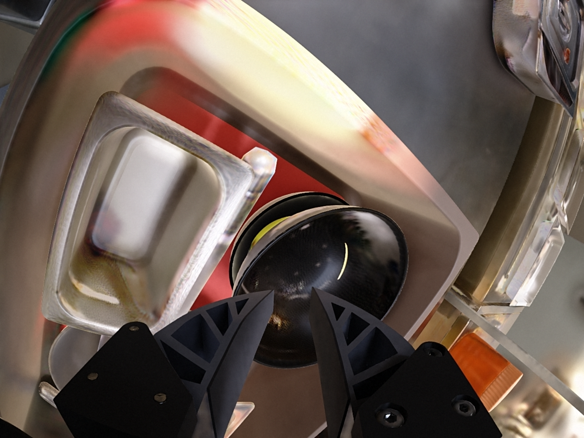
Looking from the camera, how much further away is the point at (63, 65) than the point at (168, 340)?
22 millimetres
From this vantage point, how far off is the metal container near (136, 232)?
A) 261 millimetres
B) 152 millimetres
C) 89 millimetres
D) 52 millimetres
A
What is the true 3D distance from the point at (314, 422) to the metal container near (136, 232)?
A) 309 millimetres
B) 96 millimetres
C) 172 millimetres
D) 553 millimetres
A
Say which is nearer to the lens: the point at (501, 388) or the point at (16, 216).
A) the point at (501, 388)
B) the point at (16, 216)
B
